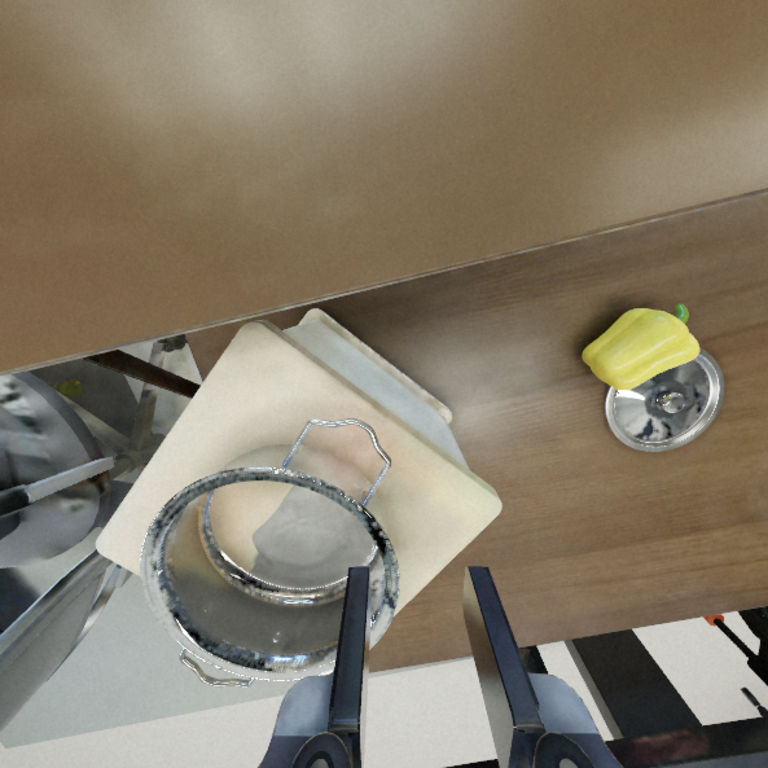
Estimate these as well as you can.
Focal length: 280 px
- Checking alignment with the yellow bell pepper: does the arm go left or right?
- Right
- Where is the point at (308, 640) left-right relative to the gripper fingers, and how far?
- 46 millimetres left
- Figure out the distance from the fingertips to the silver pot @ (225, 621).
- About 95 millimetres
